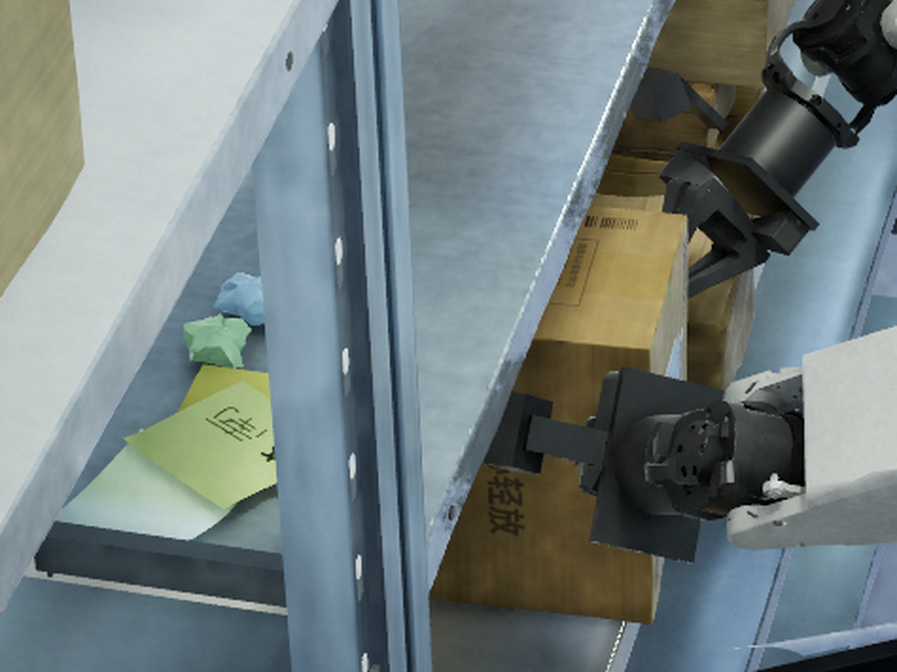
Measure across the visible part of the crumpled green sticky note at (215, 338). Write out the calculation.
True size ≈ 3.2 cm
Edge pixels: (183, 332), (245, 344)
Apparent size = √((245 − 183)² + (344 − 332)²) = 63 px
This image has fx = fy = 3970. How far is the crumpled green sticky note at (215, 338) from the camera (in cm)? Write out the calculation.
Depth = focal length × true size / apparent size = 3970 × 3.2 / 63 = 201.7 cm
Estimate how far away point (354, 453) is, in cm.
177.4
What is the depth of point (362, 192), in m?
1.70
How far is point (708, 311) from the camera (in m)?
2.58
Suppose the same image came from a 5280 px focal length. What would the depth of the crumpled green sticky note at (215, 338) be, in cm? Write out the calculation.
Depth = focal length × true size / apparent size = 5280 × 3.2 / 63 = 268.2 cm
